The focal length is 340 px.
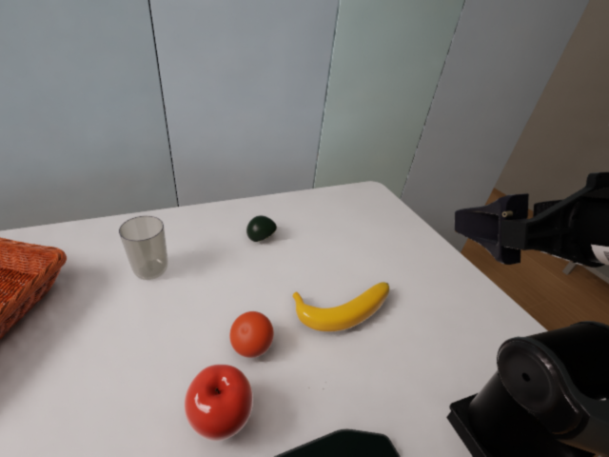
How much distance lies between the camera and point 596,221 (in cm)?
25.3

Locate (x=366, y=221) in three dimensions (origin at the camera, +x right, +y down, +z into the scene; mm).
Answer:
(146, -17, 807)

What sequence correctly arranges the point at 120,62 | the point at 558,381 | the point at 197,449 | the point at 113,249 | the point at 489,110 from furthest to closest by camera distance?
the point at 489,110, the point at 120,62, the point at 113,249, the point at 197,449, the point at 558,381

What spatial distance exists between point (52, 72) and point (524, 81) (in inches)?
50.71

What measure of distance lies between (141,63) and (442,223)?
1.213 m

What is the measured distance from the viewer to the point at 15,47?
59.0 centimetres

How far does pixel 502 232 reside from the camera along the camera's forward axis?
0.862 feet

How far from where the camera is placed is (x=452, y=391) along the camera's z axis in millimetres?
491

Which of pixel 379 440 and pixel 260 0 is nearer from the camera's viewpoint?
pixel 379 440

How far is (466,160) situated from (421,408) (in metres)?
1.022

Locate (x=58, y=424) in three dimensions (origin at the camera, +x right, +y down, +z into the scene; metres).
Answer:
(-0.296, 0.235, 0.398)

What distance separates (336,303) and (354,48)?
625mm

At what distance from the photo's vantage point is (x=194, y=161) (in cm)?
87.5

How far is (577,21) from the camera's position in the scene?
1030 mm

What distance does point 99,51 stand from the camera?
65.5 cm

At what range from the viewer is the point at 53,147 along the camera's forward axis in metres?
0.706

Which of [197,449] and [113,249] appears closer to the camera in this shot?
[197,449]
